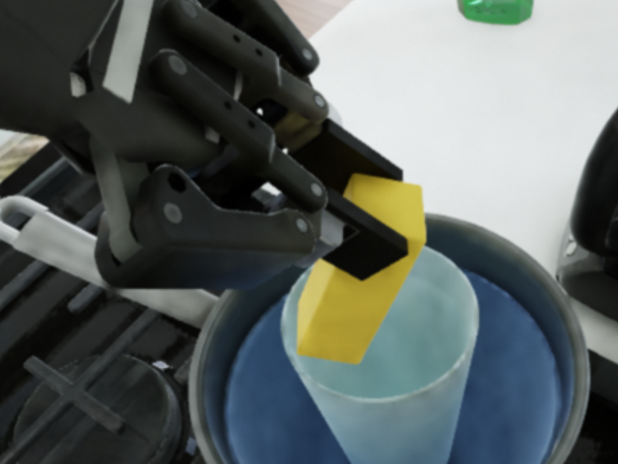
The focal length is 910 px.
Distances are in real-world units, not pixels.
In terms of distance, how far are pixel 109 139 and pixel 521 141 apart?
0.52 meters

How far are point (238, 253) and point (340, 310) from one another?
4.01 inches

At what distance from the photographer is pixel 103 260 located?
9.26 inches

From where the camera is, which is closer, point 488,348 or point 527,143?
point 488,348

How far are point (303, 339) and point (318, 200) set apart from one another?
0.306 ft

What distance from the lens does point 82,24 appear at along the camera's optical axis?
222 mm

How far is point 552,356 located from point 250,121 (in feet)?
0.84

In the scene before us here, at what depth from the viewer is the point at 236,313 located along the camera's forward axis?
0.49 m

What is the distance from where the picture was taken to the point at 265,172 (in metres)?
0.27

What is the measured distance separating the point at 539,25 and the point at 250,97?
566 mm

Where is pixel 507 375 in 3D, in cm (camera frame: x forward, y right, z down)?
(50.5, 11.1, 8.0)

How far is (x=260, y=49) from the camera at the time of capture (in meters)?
0.28

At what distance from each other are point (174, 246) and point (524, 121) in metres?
0.54

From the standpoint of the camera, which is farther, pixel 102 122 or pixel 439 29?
pixel 439 29

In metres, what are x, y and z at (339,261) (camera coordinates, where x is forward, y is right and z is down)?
(0.306, 0.010, 0.010)

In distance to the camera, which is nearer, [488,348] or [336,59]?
[488,348]

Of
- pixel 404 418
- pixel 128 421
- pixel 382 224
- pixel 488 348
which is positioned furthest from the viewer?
pixel 128 421

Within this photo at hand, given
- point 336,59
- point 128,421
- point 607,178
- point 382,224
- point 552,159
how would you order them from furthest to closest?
1. point 336,59
2. point 552,159
3. point 128,421
4. point 607,178
5. point 382,224

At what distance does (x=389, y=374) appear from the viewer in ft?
1.65

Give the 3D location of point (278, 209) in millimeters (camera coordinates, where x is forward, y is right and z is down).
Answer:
(271, -9, -7)

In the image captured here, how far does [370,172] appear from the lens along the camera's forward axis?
1.044 feet

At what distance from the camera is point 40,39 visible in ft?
0.72

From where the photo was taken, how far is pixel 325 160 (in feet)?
1.03
